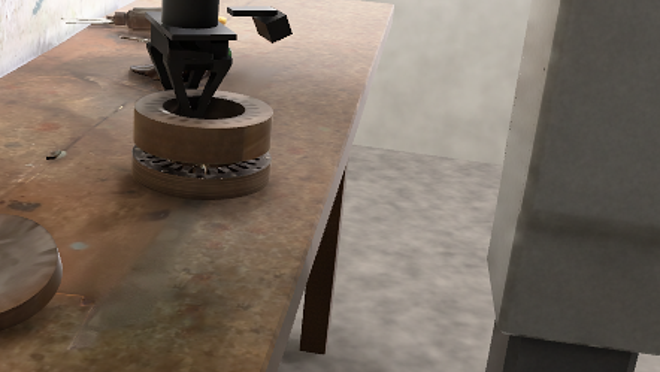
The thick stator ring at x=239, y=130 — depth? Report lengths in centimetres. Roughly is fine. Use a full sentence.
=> Seen from the camera, the thick stator ring at x=239, y=130 lies at a depth of 84 centimetres.
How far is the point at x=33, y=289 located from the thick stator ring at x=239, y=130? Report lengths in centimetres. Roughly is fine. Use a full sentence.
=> The estimated distance from the thick stator ring at x=239, y=130 to the point at x=33, y=289 is 29 centimetres.
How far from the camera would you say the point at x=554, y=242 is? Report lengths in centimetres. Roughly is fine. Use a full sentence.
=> From the viewpoint of this photo, the point at x=554, y=242 is 81 centimetres away.
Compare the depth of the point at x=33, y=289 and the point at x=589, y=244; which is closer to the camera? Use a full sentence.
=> Of the point at x=33, y=289 and the point at x=589, y=244, the one in front from the camera's view is the point at x=33, y=289.
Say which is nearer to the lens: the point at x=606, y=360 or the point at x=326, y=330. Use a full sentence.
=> Checking the point at x=606, y=360 against the point at x=326, y=330, the one with less depth is the point at x=606, y=360.
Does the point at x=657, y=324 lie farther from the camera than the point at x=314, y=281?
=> nope
